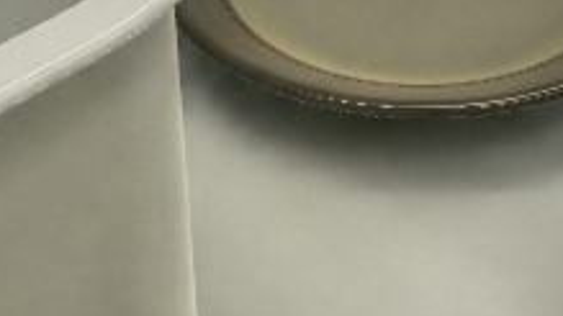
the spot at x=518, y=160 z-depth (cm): 32.6
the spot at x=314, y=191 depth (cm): 32.3
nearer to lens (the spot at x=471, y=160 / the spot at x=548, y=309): spot at x=548, y=309
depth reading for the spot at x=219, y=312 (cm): 29.2
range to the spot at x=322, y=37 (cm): 36.9
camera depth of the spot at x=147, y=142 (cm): 15.7
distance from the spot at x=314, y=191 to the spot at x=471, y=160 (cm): 5.8
